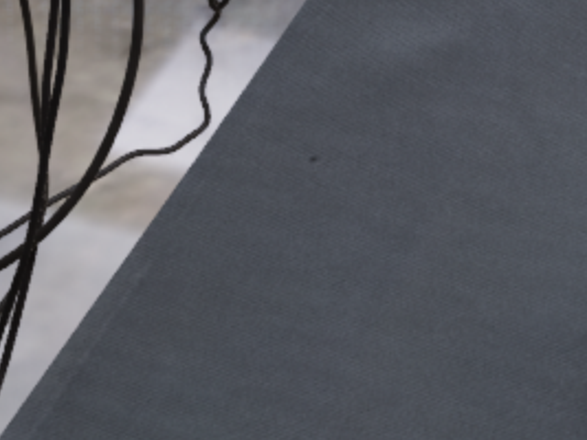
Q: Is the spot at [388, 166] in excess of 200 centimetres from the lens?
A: No.
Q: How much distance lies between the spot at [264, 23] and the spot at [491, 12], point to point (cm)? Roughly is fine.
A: 149 centimetres.
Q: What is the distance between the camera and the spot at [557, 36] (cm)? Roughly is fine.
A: 65 centimetres.
